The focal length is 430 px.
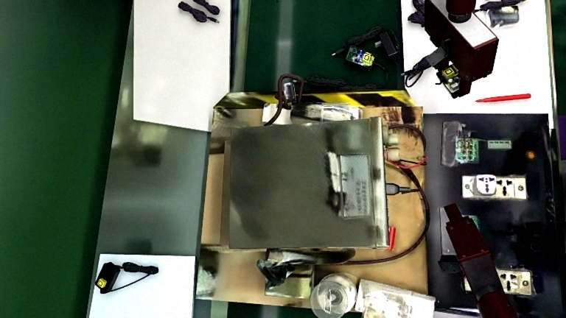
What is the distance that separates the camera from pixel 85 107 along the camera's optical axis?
2.208 meters

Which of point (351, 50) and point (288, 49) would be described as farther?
point (288, 49)

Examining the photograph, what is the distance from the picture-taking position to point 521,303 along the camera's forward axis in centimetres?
86.8

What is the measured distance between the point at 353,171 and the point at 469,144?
1.141ft

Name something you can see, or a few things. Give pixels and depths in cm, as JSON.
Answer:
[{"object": "pale green rectangular board", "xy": [504, 143], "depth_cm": 93.3}, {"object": "white plug adapter", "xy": [489, 187], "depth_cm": 88.6}, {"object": "green circuit board", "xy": [463, 154], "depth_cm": 94.3}]

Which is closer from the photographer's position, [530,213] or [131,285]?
[530,213]

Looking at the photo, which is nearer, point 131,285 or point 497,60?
point 497,60

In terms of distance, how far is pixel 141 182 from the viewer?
3.840ft

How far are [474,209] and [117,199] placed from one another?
0.892 meters

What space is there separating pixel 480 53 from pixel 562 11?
1.449 metres

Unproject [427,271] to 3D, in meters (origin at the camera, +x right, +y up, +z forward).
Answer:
(0.305, -0.238, 0.911)

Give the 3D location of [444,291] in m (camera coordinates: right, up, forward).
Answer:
(0.335, -0.274, 0.898)

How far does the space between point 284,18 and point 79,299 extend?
1.612m

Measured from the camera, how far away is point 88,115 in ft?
7.195

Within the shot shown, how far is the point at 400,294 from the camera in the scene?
877 mm

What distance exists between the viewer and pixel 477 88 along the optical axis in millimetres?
1033

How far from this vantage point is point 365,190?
2.430ft

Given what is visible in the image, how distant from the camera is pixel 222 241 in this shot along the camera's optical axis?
0.890 m
